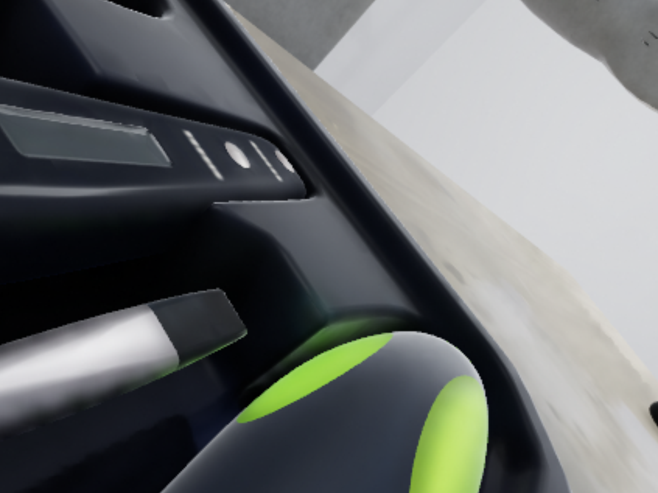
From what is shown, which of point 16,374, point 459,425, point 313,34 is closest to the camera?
point 16,374

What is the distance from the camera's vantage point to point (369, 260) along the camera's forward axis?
85 millimetres

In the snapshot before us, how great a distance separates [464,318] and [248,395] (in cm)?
3.9

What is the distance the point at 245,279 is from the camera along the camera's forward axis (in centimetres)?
6.5

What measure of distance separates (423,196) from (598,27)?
0.424 m

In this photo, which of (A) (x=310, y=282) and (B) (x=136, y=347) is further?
(A) (x=310, y=282)

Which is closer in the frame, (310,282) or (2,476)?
(2,476)

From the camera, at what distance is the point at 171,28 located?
0.086 m

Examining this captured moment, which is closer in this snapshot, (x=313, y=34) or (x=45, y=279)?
(x=45, y=279)

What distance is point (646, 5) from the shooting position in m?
0.565

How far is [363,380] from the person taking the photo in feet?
0.160

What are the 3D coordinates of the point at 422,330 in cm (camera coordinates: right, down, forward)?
(1.6, 1.5, 8.5)

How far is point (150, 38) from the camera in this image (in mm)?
75

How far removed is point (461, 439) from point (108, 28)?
6.8cm

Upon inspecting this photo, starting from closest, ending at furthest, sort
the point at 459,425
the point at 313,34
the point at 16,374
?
the point at 16,374 → the point at 459,425 → the point at 313,34

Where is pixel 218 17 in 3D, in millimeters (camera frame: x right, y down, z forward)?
(-22, -45, 100)

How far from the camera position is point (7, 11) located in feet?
0.199

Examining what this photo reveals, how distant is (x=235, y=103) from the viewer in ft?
0.280

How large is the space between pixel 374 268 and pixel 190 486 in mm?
54

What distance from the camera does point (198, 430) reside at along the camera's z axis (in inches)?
2.37

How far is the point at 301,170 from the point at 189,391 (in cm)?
4.6

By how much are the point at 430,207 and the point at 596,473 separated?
0.544ft

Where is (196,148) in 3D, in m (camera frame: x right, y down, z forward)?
(-0.017, -0.012, 0.063)
